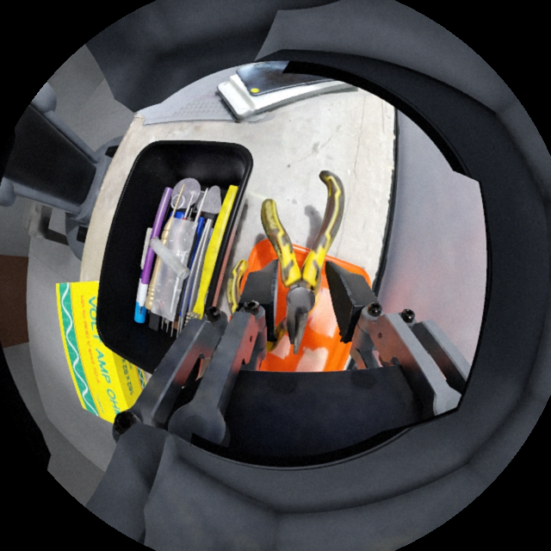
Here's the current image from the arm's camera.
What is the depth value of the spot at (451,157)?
Approx. 1.0 centimeters
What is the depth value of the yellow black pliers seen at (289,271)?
Approx. 12.5 centimeters
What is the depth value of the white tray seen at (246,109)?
Approx. 18.1 centimeters
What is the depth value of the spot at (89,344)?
Approx. 15.6 centimeters
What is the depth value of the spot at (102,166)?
Approx. 43.6 centimeters
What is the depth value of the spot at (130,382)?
Approx. 17.1 centimeters
